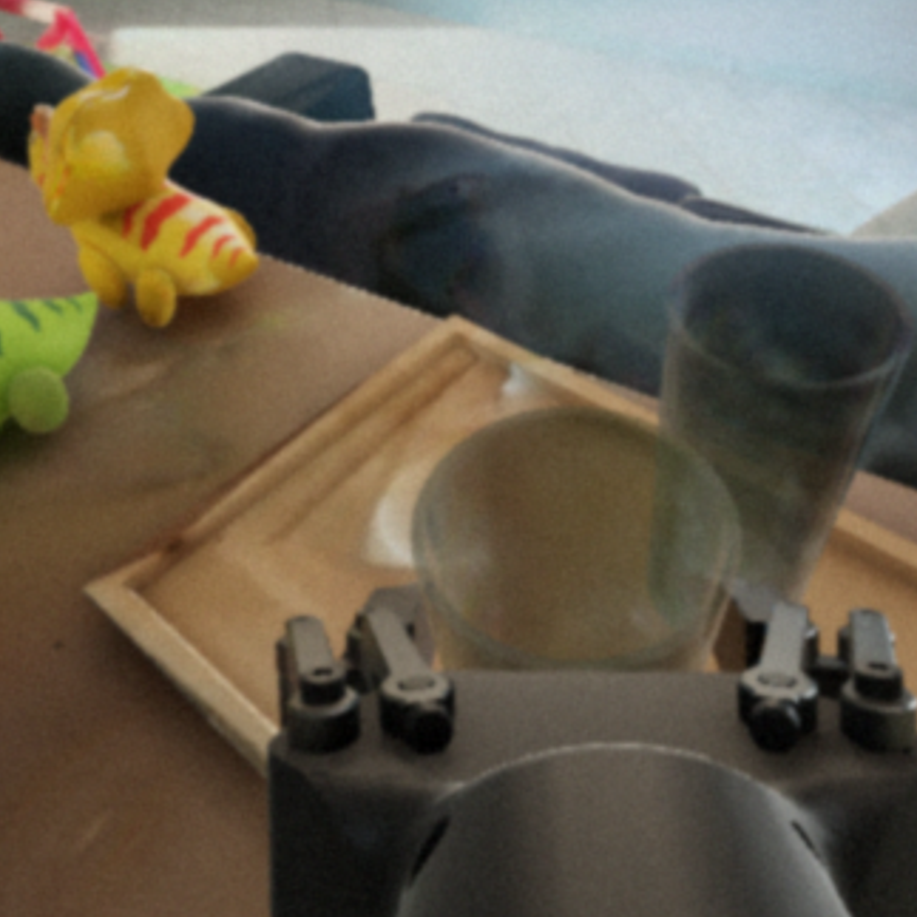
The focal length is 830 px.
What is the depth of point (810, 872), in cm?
7.8
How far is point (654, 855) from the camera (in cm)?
7.0
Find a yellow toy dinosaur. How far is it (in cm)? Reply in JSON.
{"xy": [72, 143], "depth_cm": 42.6}
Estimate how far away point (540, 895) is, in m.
0.067
